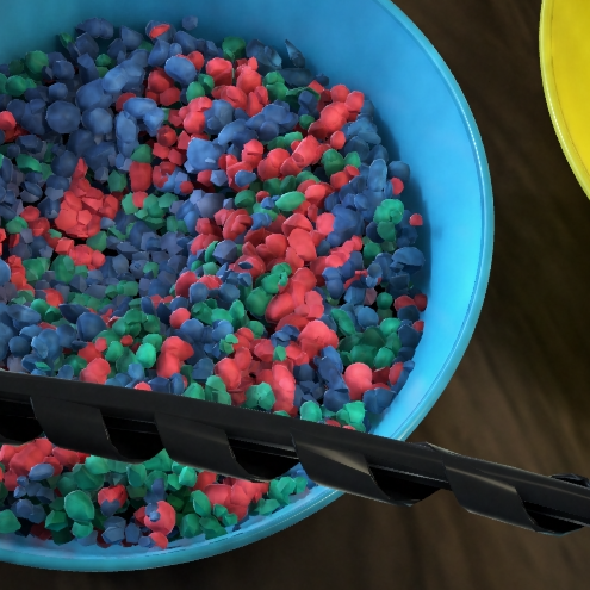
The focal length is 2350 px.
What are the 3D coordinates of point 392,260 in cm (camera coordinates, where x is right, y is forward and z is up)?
(2.3, 56.3, 0.8)

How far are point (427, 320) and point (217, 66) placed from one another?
89mm

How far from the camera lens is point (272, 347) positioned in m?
0.550

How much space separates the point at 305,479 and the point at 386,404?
2.8cm

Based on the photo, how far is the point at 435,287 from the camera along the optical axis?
55.7 centimetres

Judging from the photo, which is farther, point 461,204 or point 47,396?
point 461,204

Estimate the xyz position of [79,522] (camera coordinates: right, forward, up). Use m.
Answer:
(-0.048, 0.525, -0.051)

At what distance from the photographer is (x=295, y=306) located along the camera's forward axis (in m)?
0.557

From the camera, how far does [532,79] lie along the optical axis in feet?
2.091

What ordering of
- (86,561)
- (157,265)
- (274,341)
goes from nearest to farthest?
(86,561)
(274,341)
(157,265)

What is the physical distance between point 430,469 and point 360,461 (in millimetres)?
11

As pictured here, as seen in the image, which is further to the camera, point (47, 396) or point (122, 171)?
point (122, 171)

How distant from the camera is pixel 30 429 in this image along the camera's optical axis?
369 millimetres

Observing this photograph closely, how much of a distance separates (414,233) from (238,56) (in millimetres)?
71

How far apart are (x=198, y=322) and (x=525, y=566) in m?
0.101

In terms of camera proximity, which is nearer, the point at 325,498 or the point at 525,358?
the point at 325,498

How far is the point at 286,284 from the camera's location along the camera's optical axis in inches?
21.92

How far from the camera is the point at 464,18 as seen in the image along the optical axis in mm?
647

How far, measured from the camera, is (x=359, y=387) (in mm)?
546

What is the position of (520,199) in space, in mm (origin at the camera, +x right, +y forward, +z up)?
(59, 620, 25)

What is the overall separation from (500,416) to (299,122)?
0.293 feet

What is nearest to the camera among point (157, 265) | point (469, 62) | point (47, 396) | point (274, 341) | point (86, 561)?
point (47, 396)

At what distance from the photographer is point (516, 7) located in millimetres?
648
